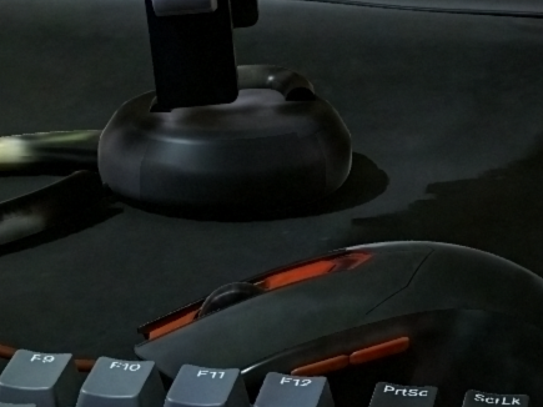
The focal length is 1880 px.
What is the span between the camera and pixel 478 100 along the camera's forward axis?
0.745 metres

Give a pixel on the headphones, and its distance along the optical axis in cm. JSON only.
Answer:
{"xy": [211, 145], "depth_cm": 62.4}

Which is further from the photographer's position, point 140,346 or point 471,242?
point 471,242

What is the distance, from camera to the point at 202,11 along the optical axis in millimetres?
479

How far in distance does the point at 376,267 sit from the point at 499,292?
0.031m

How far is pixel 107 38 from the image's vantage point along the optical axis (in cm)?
81.7

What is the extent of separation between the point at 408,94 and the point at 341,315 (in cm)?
30.3

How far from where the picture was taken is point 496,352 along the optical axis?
461 mm

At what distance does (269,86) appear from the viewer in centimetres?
67.8

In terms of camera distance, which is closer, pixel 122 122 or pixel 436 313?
pixel 436 313

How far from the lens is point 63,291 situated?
0.565 m

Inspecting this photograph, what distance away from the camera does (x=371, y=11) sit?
84.0 cm

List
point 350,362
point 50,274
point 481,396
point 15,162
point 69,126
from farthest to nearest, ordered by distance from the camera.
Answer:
point 69,126 → point 15,162 → point 50,274 → point 350,362 → point 481,396

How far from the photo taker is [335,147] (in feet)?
2.103

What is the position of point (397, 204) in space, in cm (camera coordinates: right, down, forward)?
(4.3, 0.0, 64.5)

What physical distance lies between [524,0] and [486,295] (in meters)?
0.434

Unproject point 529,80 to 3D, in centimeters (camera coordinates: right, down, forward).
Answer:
(10.3, -4.9, 75.5)

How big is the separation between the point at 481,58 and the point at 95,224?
21.8cm
